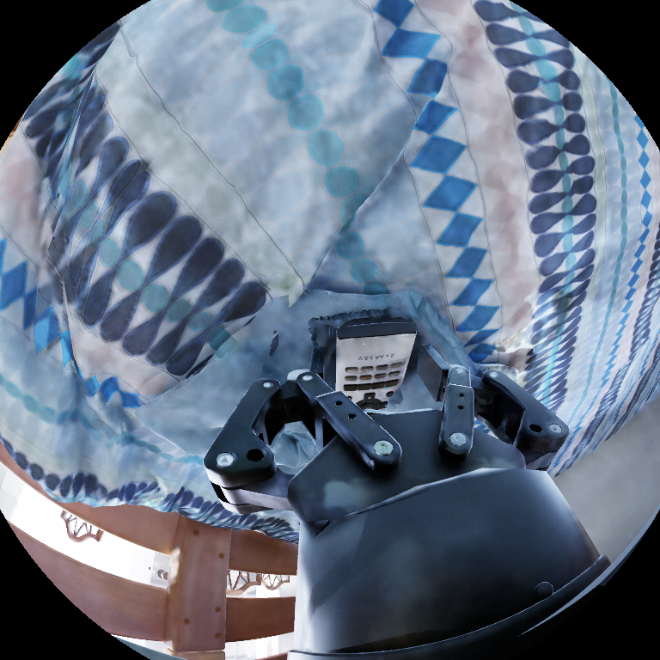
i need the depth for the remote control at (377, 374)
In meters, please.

0.172 meters

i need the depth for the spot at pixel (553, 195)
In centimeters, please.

12.6 centimeters

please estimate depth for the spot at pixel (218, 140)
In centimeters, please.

8.5 centimeters

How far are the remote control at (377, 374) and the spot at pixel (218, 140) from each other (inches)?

6.5 inches

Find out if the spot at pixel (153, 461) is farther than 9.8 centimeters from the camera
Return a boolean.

true

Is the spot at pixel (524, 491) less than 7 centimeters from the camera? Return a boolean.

true

